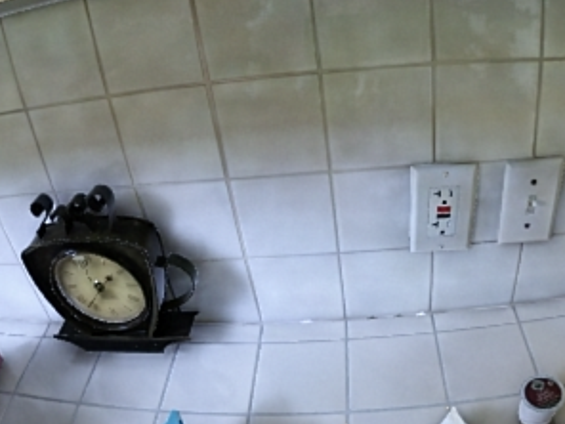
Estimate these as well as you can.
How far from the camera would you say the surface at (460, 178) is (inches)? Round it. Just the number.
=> 20
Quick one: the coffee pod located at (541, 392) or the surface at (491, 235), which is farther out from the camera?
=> surface at (491, 235)
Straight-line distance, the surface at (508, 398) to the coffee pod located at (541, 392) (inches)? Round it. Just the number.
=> 2
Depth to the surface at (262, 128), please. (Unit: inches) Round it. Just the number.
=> 20
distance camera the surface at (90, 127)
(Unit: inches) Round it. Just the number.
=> 21
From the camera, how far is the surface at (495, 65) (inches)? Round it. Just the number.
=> 17
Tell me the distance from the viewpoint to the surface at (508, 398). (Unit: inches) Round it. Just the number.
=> 20
